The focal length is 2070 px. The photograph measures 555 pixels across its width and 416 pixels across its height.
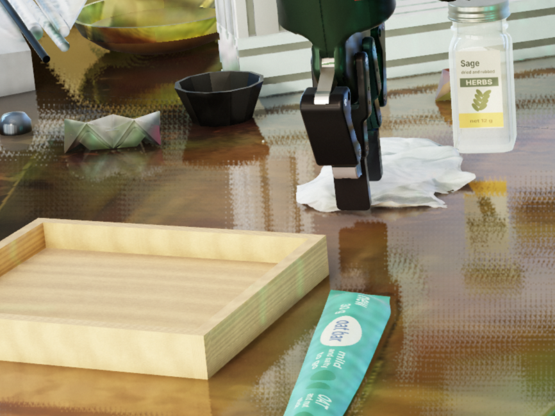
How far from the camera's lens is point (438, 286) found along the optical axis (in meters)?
1.22

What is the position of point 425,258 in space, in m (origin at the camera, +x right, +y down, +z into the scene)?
(0.091, 0.031, 1.265)

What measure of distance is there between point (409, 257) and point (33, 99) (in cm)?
56.1

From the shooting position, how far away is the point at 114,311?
119.6cm

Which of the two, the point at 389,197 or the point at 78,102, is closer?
the point at 389,197

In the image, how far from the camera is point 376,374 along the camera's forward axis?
109.3 centimetres

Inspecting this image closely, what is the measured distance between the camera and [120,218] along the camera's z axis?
4.577ft

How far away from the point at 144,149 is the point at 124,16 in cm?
40.9

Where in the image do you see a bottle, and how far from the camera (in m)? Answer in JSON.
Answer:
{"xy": [493, 91], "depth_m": 1.455}

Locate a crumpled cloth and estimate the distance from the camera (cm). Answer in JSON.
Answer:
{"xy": [401, 183], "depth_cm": 139.0}

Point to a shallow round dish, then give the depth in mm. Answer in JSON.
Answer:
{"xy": [165, 16], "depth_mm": 1947}

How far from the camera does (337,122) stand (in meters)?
1.27

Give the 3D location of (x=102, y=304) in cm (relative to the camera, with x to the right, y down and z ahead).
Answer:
(-10.2, 5.7, 120.8)

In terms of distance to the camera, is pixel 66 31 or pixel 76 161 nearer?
pixel 76 161

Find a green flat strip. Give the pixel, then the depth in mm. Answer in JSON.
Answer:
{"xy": [312, 409], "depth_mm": 1027}

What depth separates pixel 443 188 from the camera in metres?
1.39

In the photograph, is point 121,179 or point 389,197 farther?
point 121,179

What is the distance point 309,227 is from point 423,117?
10.49 inches

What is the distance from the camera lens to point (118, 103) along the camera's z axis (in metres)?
1.70

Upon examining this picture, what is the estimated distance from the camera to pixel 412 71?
5.599 ft

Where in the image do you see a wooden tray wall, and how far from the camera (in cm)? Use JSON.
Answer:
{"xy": [297, 263], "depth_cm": 120.7}

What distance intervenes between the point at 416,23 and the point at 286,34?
11.0 cm
